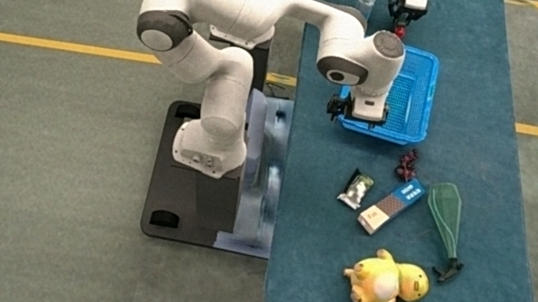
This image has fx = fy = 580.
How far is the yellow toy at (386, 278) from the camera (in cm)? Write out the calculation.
Physical span: about 19.2 cm
Opposite edges: (352, 290), (419, 267)
Span in the image = sqrt((419 - 352)^2 + (290 - 267)^2) = 71 px
Distance = focal length * physical span / span in the image = 580 * 19.2 / 71 = 156.8 cm
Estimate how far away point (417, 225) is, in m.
1.654
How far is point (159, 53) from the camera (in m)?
1.323
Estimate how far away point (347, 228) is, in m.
1.646
